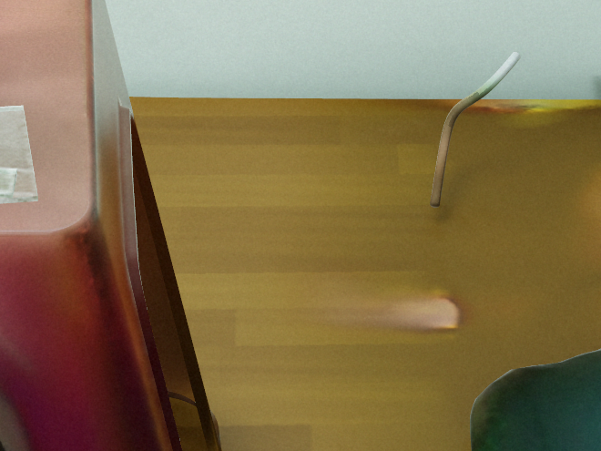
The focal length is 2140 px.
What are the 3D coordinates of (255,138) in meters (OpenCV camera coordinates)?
(-0.048, -0.092, 2.290)

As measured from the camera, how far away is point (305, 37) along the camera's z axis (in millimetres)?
2313

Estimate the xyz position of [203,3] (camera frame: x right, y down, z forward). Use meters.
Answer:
(-0.103, -0.236, 2.281)

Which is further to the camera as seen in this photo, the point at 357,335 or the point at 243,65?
the point at 243,65

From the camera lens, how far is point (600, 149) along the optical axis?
7.545ft

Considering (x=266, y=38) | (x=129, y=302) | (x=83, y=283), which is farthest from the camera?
(x=266, y=38)

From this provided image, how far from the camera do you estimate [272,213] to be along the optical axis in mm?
2182

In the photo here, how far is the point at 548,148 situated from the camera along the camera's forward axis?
7.542 ft

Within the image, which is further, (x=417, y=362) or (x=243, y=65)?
(x=243, y=65)

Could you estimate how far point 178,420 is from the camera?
1922 millimetres

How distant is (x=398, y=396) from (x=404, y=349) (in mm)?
69

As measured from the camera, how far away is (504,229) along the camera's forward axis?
7.139ft

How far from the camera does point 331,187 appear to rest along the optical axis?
87.55 inches

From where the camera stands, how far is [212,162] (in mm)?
2251

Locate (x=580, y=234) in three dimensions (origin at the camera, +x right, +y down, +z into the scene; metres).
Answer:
(0.285, 0.009, 2.174)

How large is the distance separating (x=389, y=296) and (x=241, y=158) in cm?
27.3

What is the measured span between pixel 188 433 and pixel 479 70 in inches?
25.14

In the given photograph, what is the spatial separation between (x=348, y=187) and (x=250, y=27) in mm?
215

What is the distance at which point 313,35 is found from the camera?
2311 millimetres

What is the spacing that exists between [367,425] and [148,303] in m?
0.232

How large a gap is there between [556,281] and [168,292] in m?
0.525

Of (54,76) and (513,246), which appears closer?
(54,76)

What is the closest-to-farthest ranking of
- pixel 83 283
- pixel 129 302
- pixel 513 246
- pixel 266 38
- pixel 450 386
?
1. pixel 83 283
2. pixel 129 302
3. pixel 450 386
4. pixel 513 246
5. pixel 266 38
